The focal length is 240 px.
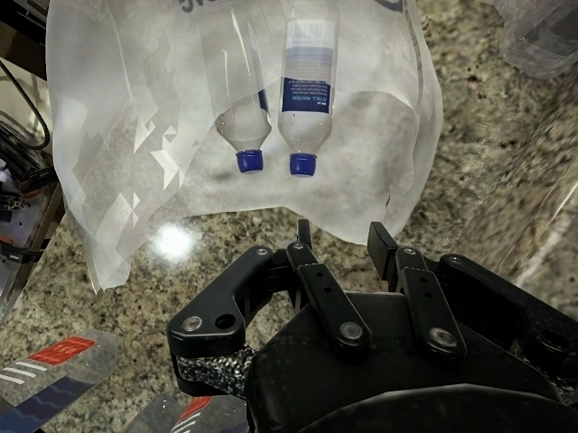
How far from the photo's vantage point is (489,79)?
0.290 m

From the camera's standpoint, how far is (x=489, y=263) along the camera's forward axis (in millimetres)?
225

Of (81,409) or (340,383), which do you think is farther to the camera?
(81,409)

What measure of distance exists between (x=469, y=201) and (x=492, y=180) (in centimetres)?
3.6

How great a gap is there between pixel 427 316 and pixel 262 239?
10.10 inches

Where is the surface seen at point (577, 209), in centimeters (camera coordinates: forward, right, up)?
(17.5, 20.8, 0.5)

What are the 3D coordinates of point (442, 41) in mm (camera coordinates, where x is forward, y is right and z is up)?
(296, 188, 213)

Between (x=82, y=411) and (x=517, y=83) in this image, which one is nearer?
(x=517, y=83)

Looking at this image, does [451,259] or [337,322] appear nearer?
[337,322]

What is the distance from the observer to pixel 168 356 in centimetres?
33.4

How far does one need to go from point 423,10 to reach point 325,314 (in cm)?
39.4

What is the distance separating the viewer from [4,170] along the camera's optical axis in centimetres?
46.5

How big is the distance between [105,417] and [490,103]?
65.6cm

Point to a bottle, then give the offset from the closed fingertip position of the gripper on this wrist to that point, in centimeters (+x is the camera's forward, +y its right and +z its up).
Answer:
[85,358], offset (12.2, -27.8, -16.0)

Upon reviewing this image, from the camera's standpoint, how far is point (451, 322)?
0.241 ft

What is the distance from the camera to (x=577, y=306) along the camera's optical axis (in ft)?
0.573

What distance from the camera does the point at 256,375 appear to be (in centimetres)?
6.4

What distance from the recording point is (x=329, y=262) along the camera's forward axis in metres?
0.309
